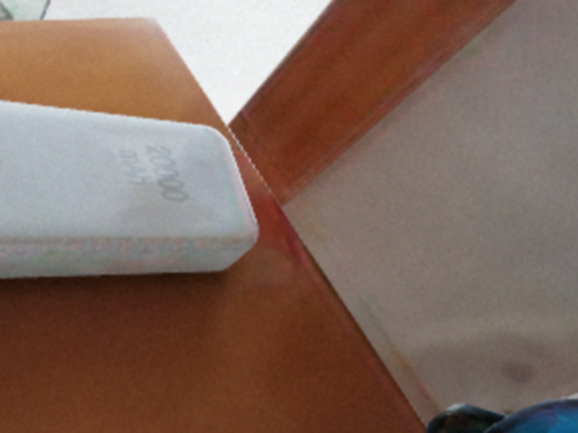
Would you say point <147, 155> lies more than 10 centimetres from where the camera is?
yep
camera to point <67, 209> distance pls
[cm]
19.9 centimetres
please estimate depth for point <69, 275>
[cm]
21.3 centimetres
Find the depth of point <177, 259>. [cm]
23.3 centimetres
Judge whether point <73, 255> lies more than 44 centimetres away from the camera.
nope
does point <49, 249> sit further than 8 centimetres away from the lens
yep
